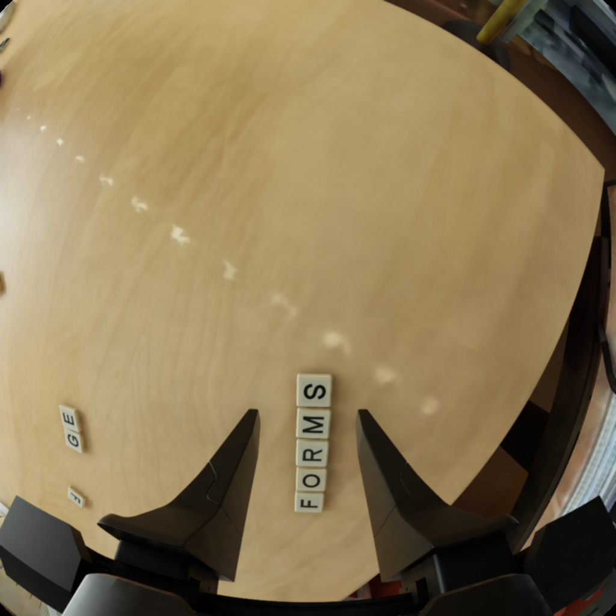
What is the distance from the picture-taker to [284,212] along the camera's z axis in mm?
145

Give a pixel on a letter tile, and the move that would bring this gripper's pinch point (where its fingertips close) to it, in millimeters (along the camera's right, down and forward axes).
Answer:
(310, 502), offset (1, 77, 39)

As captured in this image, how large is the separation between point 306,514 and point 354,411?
88 millimetres

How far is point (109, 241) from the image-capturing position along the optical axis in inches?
5.73

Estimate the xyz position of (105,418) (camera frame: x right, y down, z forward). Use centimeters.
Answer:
(-14.0, 7.7, 16.0)

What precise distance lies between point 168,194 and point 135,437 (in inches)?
6.12

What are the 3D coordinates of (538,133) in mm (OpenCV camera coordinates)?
(163, -123, 137)

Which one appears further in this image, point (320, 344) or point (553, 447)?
point (553, 447)

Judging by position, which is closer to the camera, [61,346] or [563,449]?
[61,346]

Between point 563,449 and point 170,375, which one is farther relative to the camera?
point 563,449

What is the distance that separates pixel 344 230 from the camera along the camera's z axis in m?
0.146

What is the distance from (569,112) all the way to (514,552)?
67.82 inches

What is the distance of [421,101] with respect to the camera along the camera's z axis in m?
0.136

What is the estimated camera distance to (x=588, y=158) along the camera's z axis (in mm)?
137

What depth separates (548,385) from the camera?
943mm

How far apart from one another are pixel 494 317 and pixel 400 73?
16.0cm

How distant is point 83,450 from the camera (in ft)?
0.529

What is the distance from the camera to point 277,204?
14.4 cm
